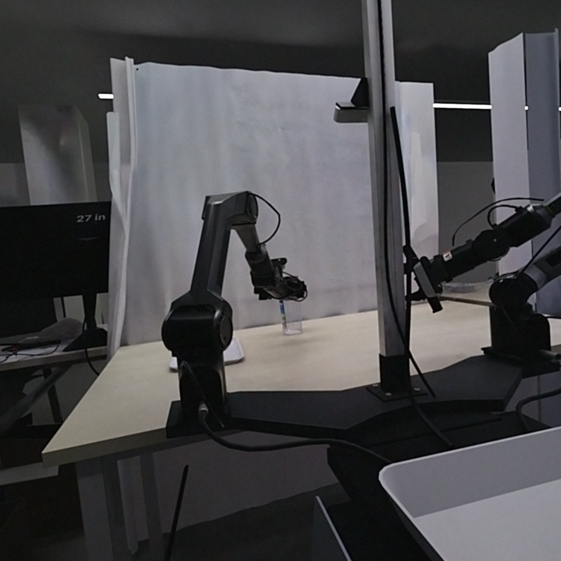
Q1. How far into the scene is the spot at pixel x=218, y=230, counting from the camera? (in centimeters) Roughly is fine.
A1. Its depth is about 59 cm.

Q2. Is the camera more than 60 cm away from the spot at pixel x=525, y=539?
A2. No

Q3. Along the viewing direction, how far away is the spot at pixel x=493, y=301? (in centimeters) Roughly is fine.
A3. The camera is 64 cm from the spot at pixel x=493, y=301.

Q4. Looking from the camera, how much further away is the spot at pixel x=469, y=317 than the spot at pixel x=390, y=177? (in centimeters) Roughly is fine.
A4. About 66 cm.

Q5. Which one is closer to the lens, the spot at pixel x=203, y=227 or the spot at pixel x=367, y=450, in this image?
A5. The spot at pixel x=367, y=450 is closer to the camera.

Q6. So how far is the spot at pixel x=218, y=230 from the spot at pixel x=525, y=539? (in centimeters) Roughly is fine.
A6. That's roughly 53 cm.

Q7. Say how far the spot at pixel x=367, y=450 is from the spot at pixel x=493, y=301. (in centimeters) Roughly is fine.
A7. approx 42 cm

